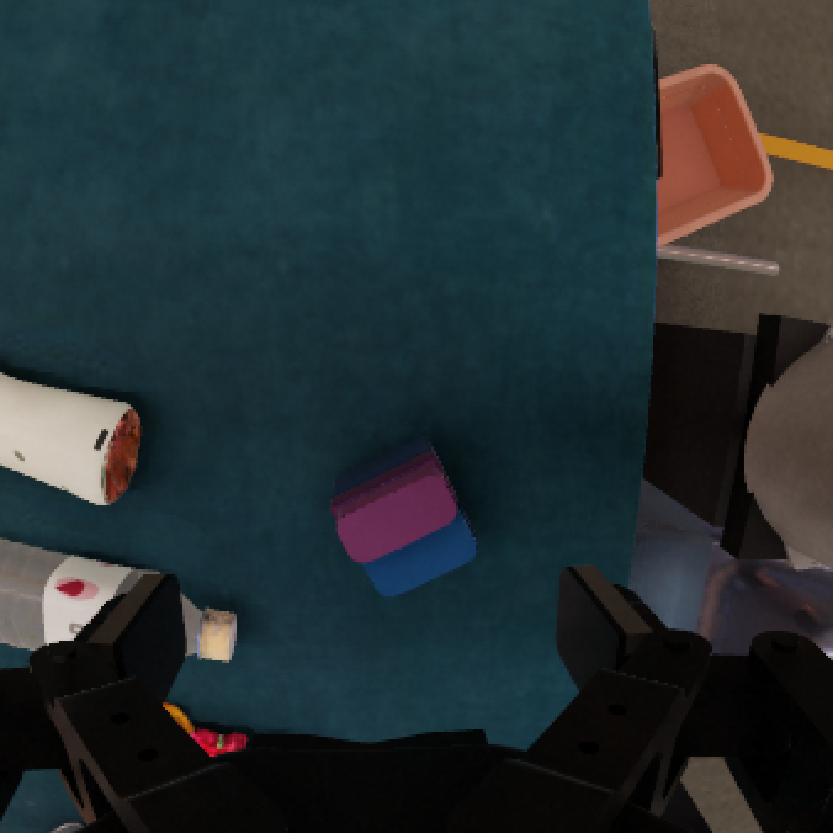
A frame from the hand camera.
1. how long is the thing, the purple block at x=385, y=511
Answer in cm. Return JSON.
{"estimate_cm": 6.4}
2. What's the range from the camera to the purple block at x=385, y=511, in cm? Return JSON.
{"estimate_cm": 33.7}
